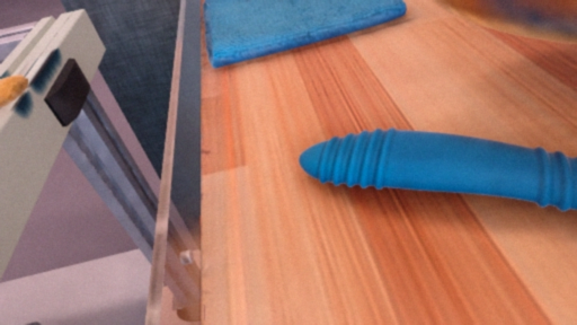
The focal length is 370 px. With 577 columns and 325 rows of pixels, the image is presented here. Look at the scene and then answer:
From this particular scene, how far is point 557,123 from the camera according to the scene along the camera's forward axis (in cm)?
12.4

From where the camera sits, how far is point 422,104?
14.4 cm

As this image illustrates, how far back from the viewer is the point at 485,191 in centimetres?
9.4

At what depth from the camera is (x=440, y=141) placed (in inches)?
4.09

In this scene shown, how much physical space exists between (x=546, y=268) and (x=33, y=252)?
39.32 inches

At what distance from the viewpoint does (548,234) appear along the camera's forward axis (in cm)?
9.6

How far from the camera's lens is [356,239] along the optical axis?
0.104 meters

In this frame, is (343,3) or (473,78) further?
(343,3)

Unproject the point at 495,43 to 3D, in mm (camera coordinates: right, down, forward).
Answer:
(93, -54, 168)

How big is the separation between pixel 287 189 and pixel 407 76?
7.8 cm

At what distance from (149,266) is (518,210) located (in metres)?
0.508

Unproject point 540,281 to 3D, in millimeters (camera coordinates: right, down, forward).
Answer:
(59, 28, 87)

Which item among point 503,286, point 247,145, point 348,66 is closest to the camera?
point 503,286

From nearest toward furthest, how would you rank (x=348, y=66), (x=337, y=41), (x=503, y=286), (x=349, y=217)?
(x=503, y=286) → (x=349, y=217) → (x=348, y=66) → (x=337, y=41)

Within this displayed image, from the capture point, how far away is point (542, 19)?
77mm

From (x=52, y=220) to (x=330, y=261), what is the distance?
1001mm

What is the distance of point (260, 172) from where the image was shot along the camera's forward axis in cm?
13.1

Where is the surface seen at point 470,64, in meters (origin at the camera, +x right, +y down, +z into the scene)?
(0.078, -0.042, 0.158)

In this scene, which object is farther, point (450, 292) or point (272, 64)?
point (272, 64)

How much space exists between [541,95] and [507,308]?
89 millimetres

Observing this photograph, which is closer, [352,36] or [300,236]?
[300,236]

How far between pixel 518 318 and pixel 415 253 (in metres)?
0.026

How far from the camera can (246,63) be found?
0.193 metres
